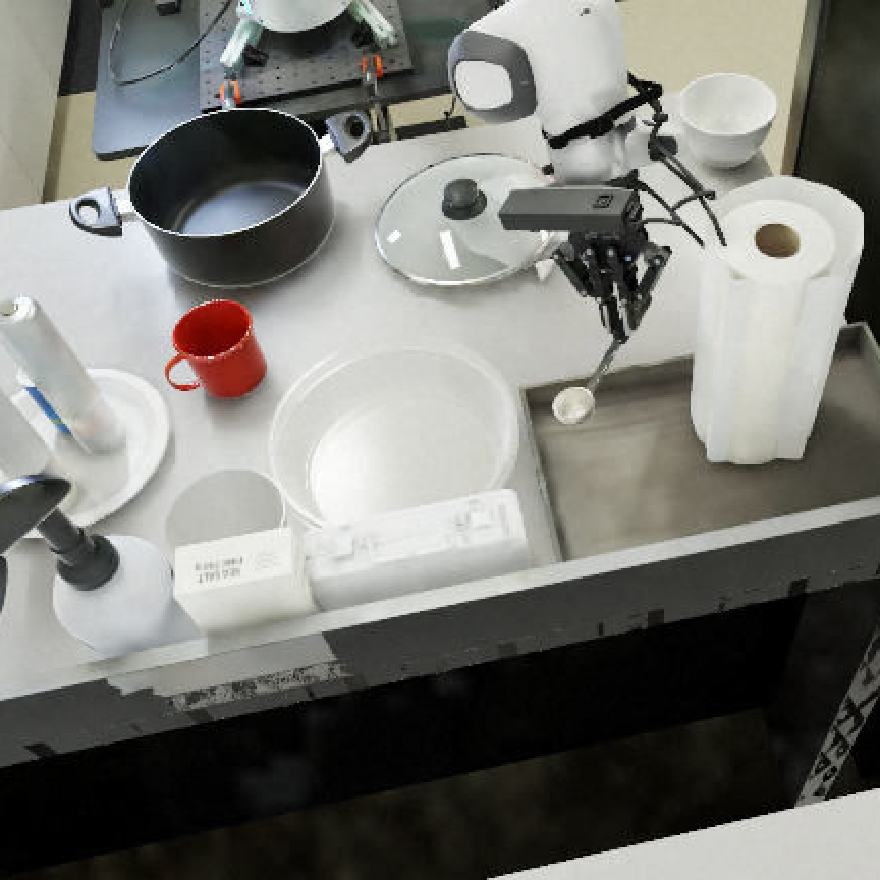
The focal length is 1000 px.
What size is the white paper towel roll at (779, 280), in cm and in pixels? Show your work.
Real size ≈ 29.7 cm
Opposite edges: (763, 462), (789, 177)
Size in the image = √((789 − 763)² + (462 − 177)²) = 286 px
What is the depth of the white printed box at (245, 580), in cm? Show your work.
Real size ≈ 11.2 cm
Opposite edges: (173, 596), (307, 568)
Size in the image = √((307 − 173)² + (596 − 568)²) = 137 px
Depth = focal length × real size ÷ size in the image = 1000 × 11.2 ÷ 137 = 81.8 cm
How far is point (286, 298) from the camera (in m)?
1.27
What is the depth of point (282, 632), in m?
0.89
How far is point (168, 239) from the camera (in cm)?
120.9
